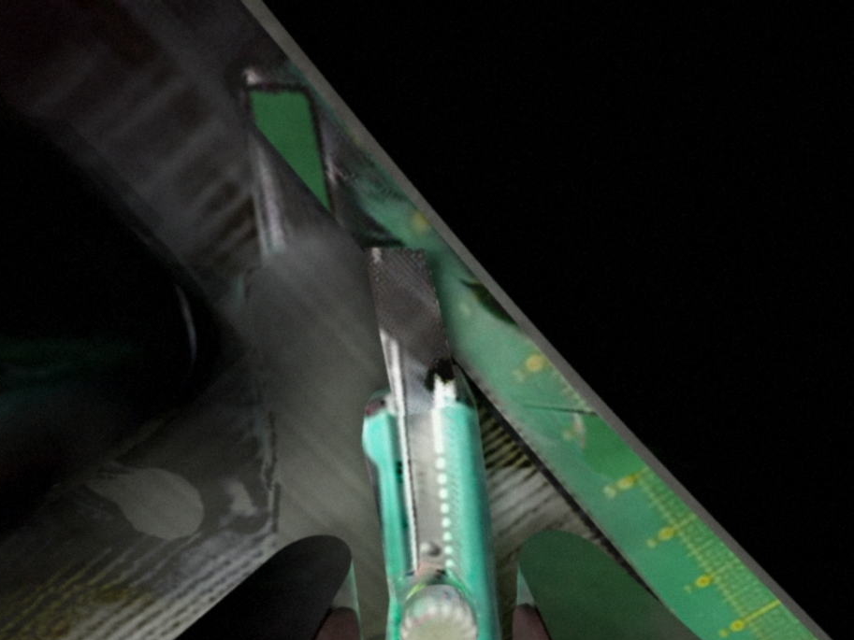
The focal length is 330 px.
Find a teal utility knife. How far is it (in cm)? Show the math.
Position in the image: (433, 624)
Edge pixels: (371, 485), (486, 477)
Span in the image = √((486 − 371)² + (485 − 477)²) = 115 px
Actual span ≈ 3.3 cm
Distance from the camera = focal length × actual span ÷ span in the image = 330 × 3.3 ÷ 115 = 9.5 cm
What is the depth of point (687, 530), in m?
0.109
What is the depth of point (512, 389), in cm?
9.7
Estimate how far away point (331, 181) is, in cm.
8.4
